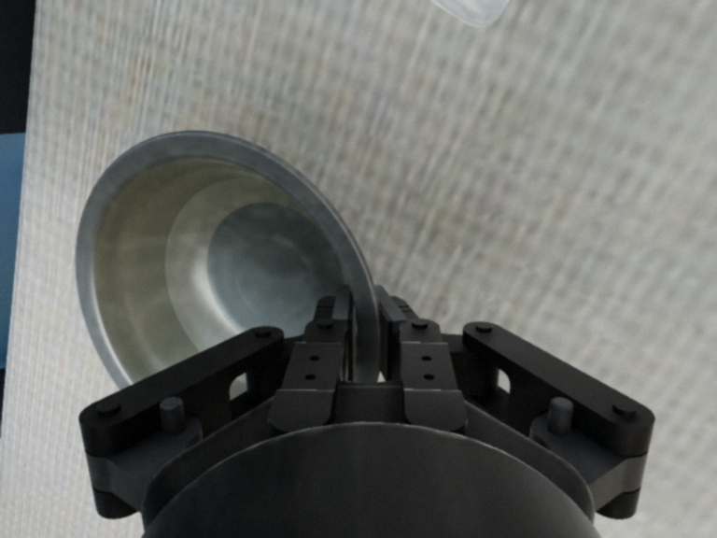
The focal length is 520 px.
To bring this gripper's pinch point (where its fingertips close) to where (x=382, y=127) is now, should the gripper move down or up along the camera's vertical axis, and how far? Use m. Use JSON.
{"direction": "up", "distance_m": 0.083}

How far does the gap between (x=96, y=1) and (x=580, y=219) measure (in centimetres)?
26.6

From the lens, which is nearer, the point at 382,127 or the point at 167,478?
the point at 167,478

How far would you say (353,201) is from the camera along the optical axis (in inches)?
10.10

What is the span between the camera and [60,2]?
11.01 inches

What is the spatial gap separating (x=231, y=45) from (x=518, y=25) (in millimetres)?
135

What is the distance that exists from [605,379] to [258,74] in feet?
0.722

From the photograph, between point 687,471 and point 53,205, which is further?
point 53,205

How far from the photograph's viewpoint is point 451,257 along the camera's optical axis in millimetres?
248

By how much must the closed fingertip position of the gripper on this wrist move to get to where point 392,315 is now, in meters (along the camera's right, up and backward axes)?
(0.009, 0.002, 0.028)

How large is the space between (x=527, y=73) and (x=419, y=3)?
0.055 meters

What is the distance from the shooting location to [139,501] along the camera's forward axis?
0.107 metres

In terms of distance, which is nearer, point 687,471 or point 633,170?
point 633,170

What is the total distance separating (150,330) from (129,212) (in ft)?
0.184

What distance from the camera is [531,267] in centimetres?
23.7

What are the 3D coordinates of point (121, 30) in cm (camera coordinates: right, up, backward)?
(-12.4, 12.5, -27.2)

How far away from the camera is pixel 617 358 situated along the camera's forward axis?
23.6 centimetres

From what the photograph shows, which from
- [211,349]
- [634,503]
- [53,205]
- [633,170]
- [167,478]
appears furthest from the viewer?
[53,205]

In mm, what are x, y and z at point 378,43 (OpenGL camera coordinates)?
(9, 100, -230)

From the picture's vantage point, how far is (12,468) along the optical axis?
0.427 metres

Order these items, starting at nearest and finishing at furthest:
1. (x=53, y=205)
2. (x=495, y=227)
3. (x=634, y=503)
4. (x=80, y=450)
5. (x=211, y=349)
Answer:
(x=634, y=503)
(x=211, y=349)
(x=495, y=227)
(x=53, y=205)
(x=80, y=450)

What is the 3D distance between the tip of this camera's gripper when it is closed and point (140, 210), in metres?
0.101

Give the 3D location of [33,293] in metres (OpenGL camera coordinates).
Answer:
(-0.223, -0.017, -0.356)

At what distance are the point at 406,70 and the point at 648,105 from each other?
9.9cm

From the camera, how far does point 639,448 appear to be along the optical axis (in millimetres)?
110

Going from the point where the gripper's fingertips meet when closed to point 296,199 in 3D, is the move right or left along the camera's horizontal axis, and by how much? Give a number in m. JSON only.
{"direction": "left", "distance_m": 0.022}

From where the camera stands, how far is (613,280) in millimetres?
226
